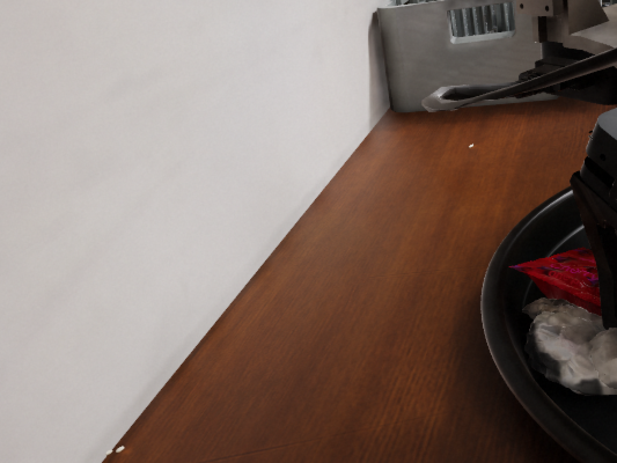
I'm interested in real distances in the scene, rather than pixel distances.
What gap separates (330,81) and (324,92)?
18 millimetres

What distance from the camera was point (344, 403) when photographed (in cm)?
33.9

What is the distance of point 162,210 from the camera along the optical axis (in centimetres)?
39.0

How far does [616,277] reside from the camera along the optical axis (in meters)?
0.284

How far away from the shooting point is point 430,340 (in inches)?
14.59

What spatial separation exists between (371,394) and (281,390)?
45 mm

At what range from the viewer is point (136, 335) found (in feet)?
1.196

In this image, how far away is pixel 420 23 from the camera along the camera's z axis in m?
0.706

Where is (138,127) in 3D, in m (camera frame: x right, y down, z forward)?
(-0.084, -0.051, 0.373)

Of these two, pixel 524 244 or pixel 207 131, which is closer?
pixel 524 244

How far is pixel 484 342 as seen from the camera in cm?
36.0

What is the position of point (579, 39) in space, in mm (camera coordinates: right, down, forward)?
(100, -70, 274)

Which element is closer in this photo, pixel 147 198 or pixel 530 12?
pixel 530 12

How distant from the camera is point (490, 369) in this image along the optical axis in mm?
339

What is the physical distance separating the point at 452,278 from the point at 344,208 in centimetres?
14.6

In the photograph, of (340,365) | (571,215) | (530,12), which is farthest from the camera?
(571,215)

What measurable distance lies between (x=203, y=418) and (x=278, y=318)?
0.284 ft
